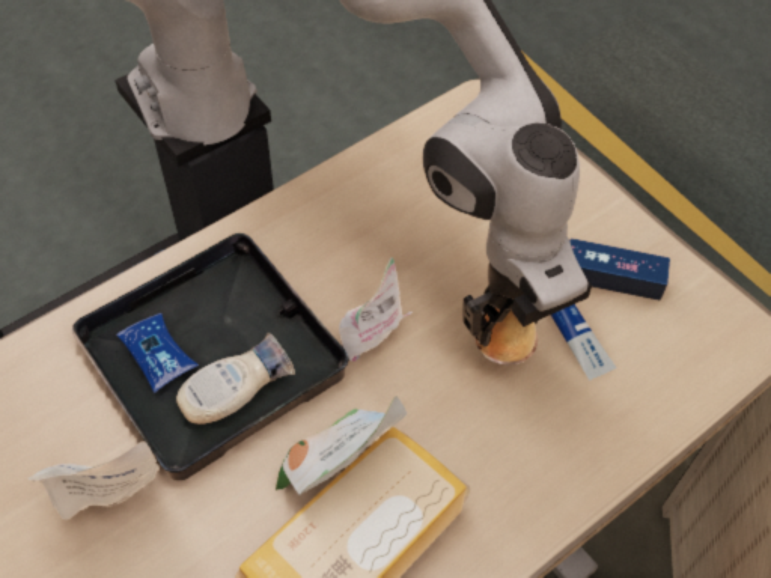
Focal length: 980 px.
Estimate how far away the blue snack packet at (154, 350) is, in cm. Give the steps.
True size ≈ 5.7 cm
Edge pixels: (137, 362), (173, 339)
Apparent size = √((173 − 137)² + (362 − 339)²) = 43 px
Distance from the camera = focal length × true size / apparent size = 980 × 5.7 / 43 = 129.9 cm
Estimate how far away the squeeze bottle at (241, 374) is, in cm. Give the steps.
True size ≈ 15.0 cm
Edge pixels: (182, 411), (283, 350)
Apparent size = √((283 − 182)² + (411 − 350)²) = 118 px
Distance from the camera = focal length × true size / apparent size = 980 × 15.0 / 118 = 124.6 cm
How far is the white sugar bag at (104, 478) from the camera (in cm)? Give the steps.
True size ≈ 13.2 cm
Edge pixels: (48, 496), (157, 463)
Apparent size = √((157 − 48)² + (496 − 463)²) = 114 px
Distance from the camera = focal length × true size / apparent size = 980 × 13.2 / 114 = 113.5 cm
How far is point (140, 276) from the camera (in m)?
1.405
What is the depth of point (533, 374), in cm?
132.6
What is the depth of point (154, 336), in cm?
131.9
